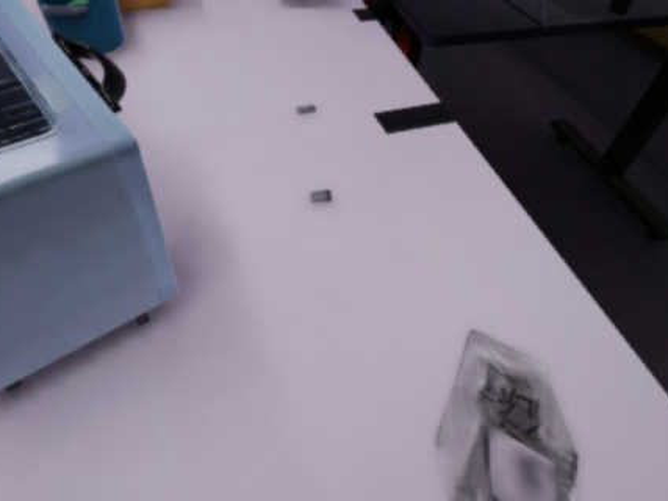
What depth would a depth sensor at the camera report for the point at [360, 226]? A rough figure will do. 55 cm
What depth would a depth sensor at the camera report for the point at [585, 152]? A rough figure will do. 183 cm
which one is more distant the point at [99, 129] or the point at [180, 198] the point at [180, 198]
What distance is the point at [640, 285] from the camera at? A rough figure will do. 153 cm
is the point at [595, 387] closer than 60 cm to the camera yep
Distance, the point at [595, 387] to the point at [585, 152]? A rough figure will do. 164 cm
For this image, determine the depth of the point at [424, 14]. A rough figure will do. 83 cm
what's the real distance the point at [640, 285] to the point at [99, 129]
A rough figure will do. 167 cm
